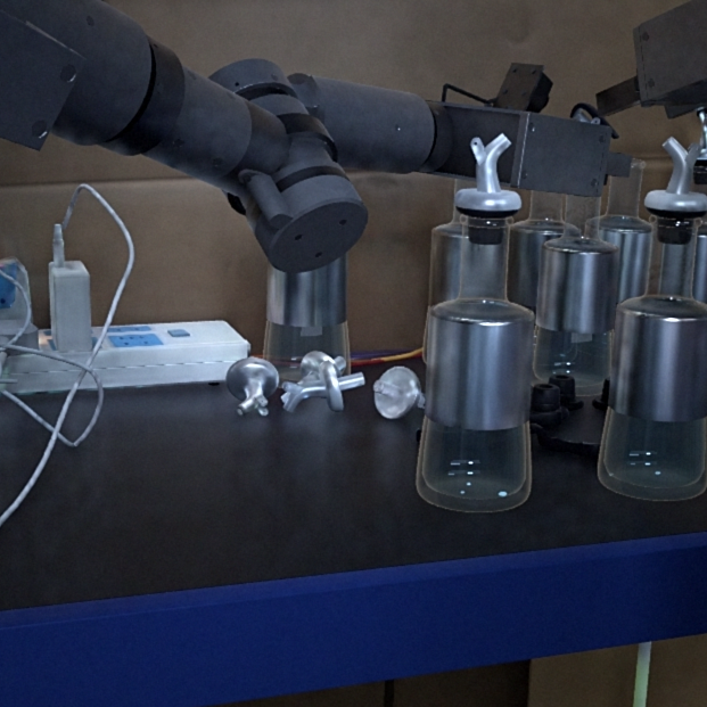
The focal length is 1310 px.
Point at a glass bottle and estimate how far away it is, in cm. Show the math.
Location: (491, 397)
Edge pixels: (473, 512), (479, 218)
Size in pixels = sqrt((479 - 473)^2 + (512 - 218)^2) = 294 px
True size: about 15.3 cm
Depth = focal length * true size / size in pixels = 1310 * 15.3 / 294 = 68.2 cm
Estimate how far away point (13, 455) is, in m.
0.758
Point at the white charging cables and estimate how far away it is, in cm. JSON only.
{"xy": [19, 334], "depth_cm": 83.8}
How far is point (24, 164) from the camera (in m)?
0.908
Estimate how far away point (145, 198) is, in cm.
94.4
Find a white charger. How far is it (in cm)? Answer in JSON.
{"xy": [73, 335], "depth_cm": 87.1}
